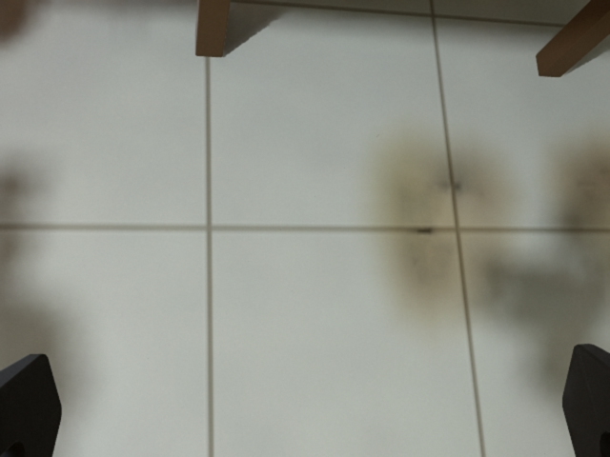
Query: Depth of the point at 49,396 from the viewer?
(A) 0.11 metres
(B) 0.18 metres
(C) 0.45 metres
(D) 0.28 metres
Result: A
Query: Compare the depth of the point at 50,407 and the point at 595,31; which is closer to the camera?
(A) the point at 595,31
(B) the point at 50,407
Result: B
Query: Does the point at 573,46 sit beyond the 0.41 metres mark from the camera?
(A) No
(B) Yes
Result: B
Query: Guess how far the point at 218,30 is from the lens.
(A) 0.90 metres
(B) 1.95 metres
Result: A
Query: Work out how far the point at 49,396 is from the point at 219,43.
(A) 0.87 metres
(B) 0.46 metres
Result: A
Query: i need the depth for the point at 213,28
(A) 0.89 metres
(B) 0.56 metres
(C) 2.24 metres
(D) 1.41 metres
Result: A
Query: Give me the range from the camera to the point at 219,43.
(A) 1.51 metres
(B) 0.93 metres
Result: B
